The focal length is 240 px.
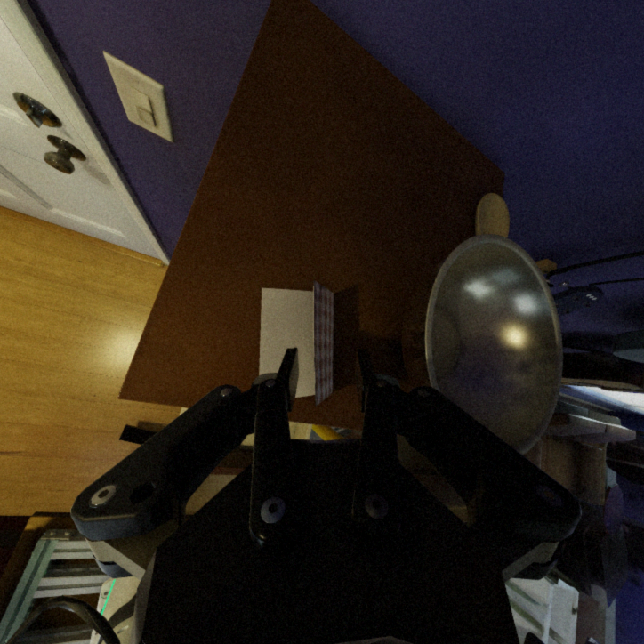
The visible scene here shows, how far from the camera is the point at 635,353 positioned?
2.102 feet

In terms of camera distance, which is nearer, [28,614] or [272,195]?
[272,195]

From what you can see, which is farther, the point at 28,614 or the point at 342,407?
the point at 28,614

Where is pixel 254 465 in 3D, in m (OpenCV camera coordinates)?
(-0.019, 0.042, 0.072)

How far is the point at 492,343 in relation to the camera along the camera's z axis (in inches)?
11.48

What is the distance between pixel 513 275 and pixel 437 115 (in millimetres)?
233

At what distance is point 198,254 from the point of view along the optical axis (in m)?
0.19

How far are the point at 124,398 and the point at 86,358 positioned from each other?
1585 millimetres

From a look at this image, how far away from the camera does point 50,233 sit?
1.26 metres

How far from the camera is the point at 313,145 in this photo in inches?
9.14

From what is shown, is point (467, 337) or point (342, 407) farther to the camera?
point (467, 337)

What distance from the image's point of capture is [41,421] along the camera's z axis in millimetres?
1220

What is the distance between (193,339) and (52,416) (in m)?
1.69

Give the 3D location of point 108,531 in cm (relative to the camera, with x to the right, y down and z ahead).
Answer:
(-5.5, 5.4, 6.4)

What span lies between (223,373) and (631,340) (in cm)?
98.2

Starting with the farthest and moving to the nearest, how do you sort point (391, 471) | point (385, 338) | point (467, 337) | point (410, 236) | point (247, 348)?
1. point (467, 337)
2. point (410, 236)
3. point (385, 338)
4. point (247, 348)
5. point (391, 471)

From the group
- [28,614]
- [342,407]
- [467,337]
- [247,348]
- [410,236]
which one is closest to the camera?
[247,348]

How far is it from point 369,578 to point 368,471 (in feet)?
0.07

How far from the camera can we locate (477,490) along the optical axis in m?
0.08

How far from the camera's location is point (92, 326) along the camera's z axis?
1.31m

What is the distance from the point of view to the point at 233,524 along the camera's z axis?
0.06m

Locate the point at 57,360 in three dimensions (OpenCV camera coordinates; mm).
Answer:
(-1333, 191, 1253)

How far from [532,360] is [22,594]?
43.24 inches
